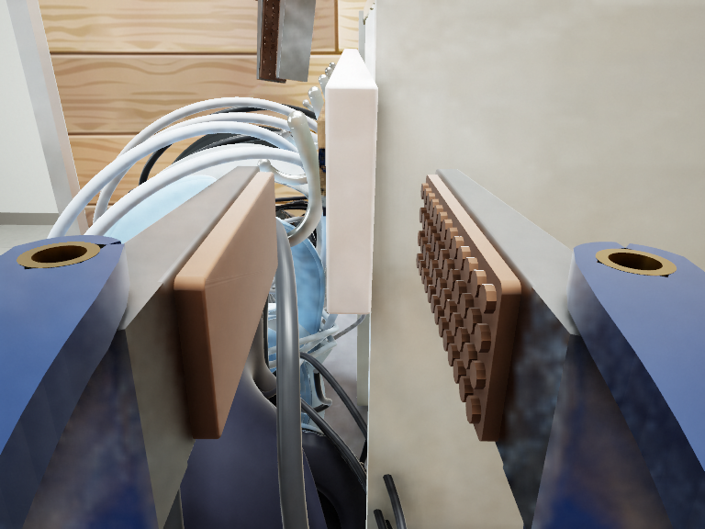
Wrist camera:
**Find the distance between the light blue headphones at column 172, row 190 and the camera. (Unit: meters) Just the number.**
0.241

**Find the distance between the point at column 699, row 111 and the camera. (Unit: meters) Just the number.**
0.149

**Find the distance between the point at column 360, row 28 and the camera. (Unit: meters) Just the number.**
0.424

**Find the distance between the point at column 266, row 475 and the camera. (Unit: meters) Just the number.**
0.138

